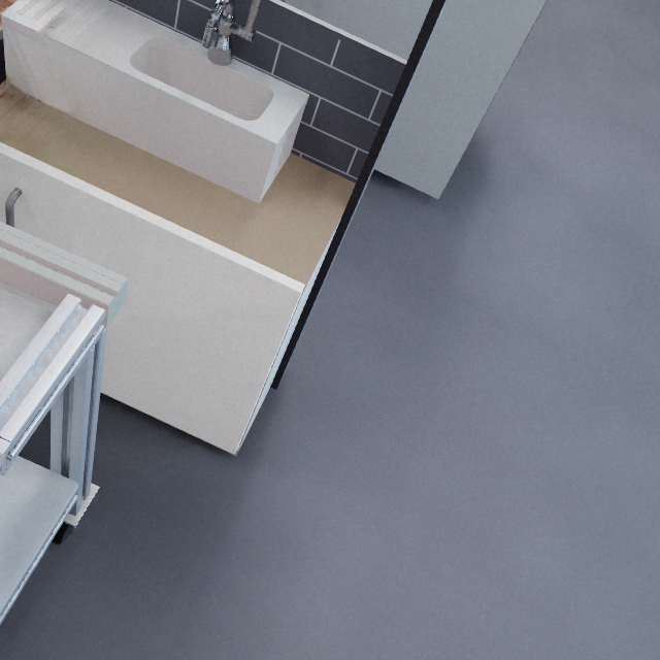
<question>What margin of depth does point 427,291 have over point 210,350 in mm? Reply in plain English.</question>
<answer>547 millimeters more distance.</answer>
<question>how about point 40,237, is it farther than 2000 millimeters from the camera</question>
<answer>No.</answer>
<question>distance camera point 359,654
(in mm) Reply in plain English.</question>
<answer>It's about 1144 millimeters away.</answer>
